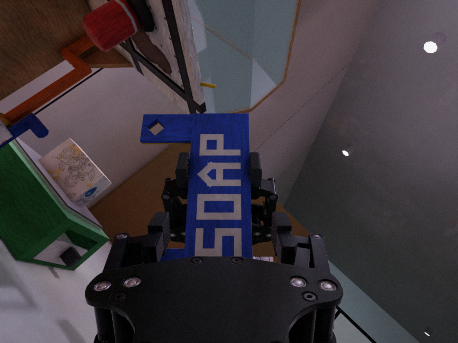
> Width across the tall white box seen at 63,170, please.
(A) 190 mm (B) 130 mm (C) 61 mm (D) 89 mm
(C)
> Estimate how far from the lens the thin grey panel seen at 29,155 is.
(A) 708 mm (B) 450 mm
(B)
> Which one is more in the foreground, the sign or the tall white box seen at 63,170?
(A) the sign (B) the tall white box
(A)
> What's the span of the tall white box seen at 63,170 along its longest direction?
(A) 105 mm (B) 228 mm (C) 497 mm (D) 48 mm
(A)
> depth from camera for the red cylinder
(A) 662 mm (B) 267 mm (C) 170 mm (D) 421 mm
(B)
